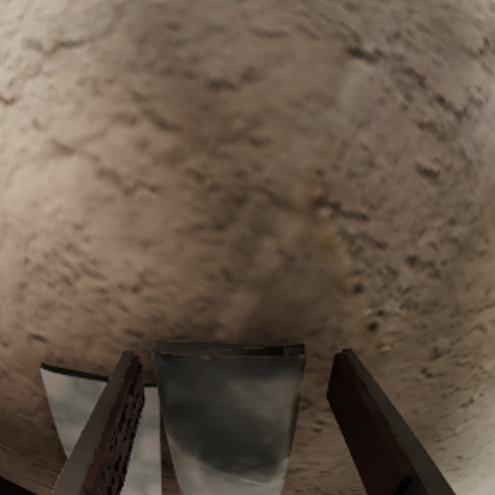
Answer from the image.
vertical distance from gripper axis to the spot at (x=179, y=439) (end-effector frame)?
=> Down 1.4 inches
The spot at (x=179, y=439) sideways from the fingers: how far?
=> Left 0.9 inches
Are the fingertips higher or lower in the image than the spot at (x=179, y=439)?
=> Higher
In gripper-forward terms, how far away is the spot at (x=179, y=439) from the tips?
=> Approximately 0.2 inches
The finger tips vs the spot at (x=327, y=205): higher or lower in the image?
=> Lower
